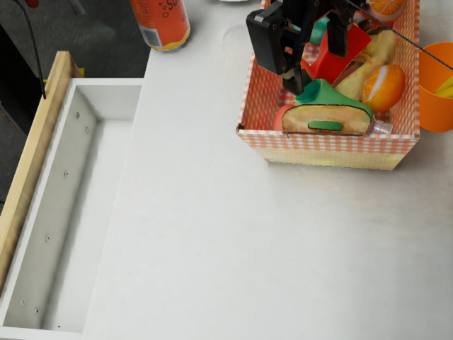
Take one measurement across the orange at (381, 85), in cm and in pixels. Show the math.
Physical size ≈ 4.2 cm
Edges: (370, 74), (398, 101)
Size in pixels = √((398 - 370)² + (101 - 74)²) = 39 px
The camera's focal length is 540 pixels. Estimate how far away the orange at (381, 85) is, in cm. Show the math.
Depth = focal length × physical size / size in pixels = 540 × 4.2 / 39 = 58.2 cm
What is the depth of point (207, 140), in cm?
66.3
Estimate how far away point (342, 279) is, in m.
0.555
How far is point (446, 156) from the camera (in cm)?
60.8
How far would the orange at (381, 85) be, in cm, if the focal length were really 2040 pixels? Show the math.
Depth = focal length × physical size / size in pixels = 2040 × 4.2 / 39 = 219.7 cm
